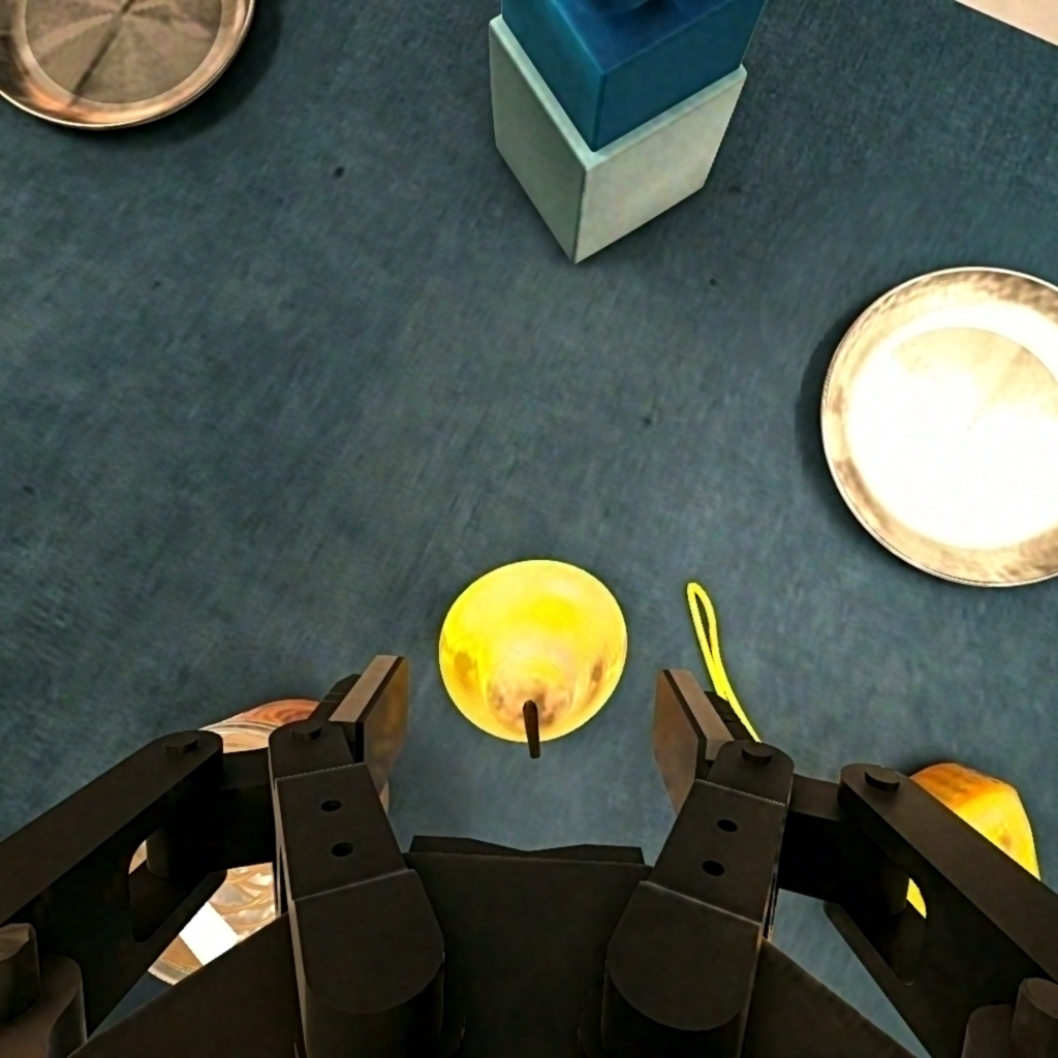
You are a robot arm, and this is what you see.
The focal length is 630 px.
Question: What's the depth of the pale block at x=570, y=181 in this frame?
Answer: 23.8 centimetres

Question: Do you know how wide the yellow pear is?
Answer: 6.7 centimetres

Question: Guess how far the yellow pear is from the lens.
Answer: 19.9 centimetres

